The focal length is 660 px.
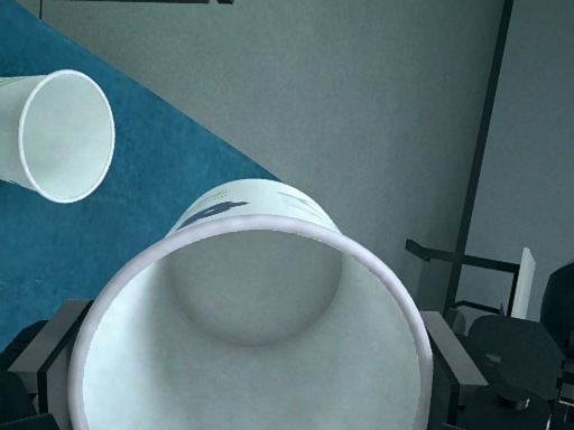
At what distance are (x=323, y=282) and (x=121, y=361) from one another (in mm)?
72

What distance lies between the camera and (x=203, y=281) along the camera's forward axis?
199mm

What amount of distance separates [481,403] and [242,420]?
0.262ft

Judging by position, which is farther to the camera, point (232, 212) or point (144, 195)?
point (144, 195)

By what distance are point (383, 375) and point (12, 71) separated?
14.25 inches

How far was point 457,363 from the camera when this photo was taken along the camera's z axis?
12.1 centimetres

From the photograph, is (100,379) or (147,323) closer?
(100,379)

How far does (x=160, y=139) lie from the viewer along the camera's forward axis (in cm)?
57.4

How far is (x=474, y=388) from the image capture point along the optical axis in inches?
4.48

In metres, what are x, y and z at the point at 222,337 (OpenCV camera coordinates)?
(-0.020, 0.038, 0.204)

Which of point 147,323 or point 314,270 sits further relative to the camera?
point 314,270

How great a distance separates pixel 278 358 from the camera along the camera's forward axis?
7.75 inches

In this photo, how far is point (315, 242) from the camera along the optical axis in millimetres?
198

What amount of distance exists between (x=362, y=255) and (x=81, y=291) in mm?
434

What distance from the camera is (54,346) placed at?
0.121 m

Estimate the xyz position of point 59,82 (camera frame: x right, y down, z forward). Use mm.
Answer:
(-130, -76, 379)

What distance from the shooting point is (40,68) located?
444 mm
